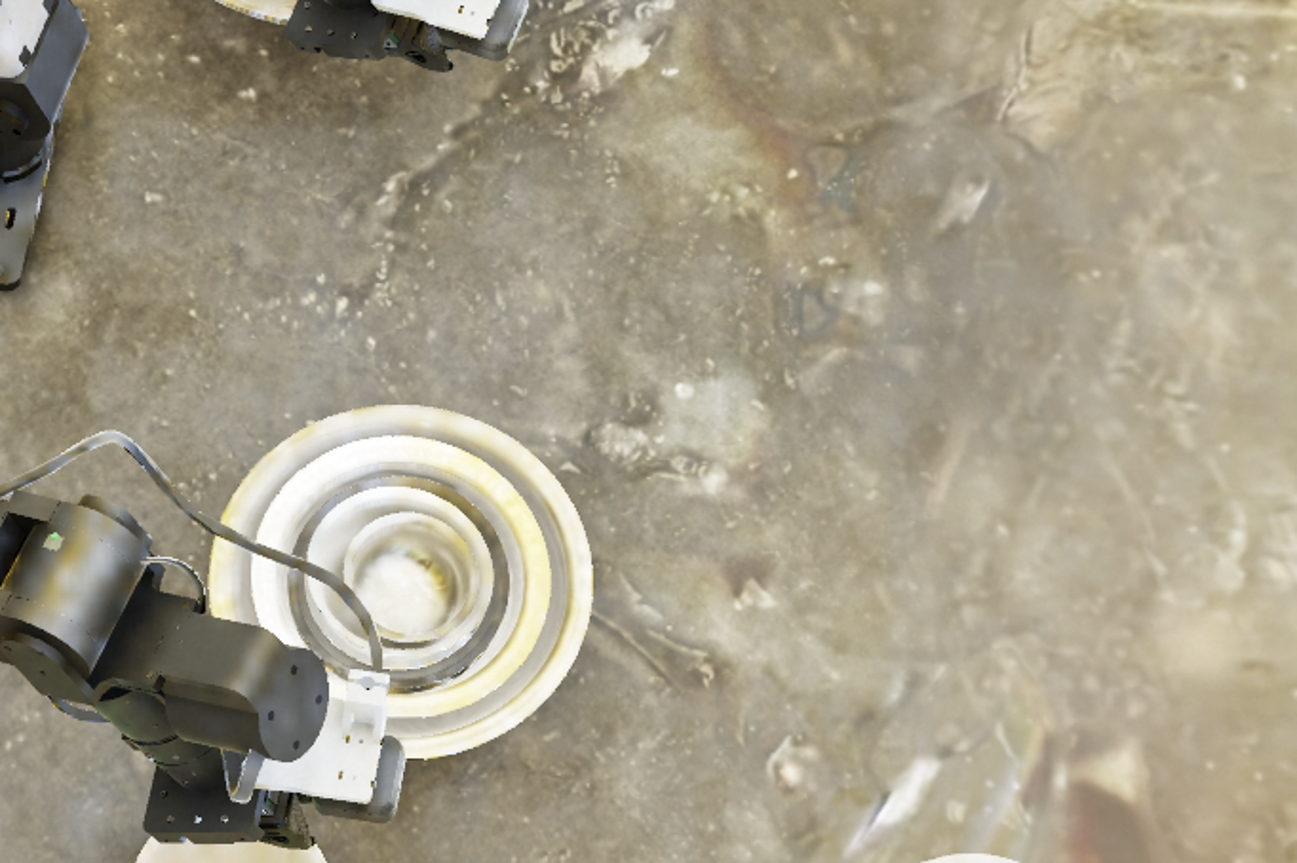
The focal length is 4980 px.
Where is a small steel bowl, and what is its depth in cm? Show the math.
Location: (404, 575)
Opposite edges: (376, 520), (451, 630)
Span in the image = √((451 - 376)² + (630 - 520)²) = 133 px
Physical span ≈ 8.2 cm
Depth = focal length · physical span / span in the image = 4980 · 8.2 / 133 = 307.0 cm
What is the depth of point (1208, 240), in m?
3.081
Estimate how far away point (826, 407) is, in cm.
303.1
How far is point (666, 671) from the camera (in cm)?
296.1
